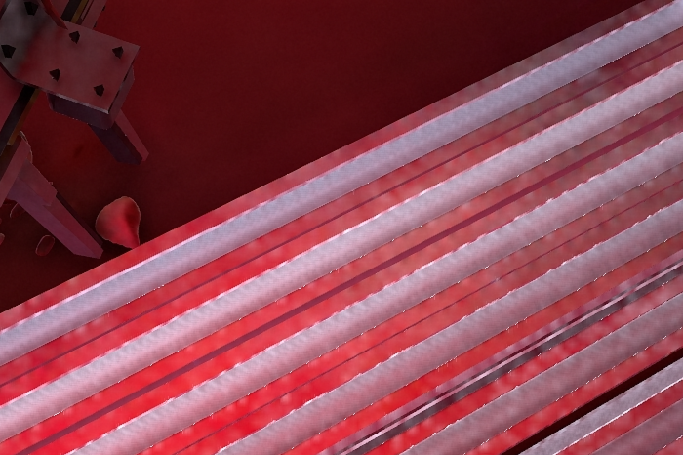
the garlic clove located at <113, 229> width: 1.9 cm.
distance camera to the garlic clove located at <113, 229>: 47.8 cm.
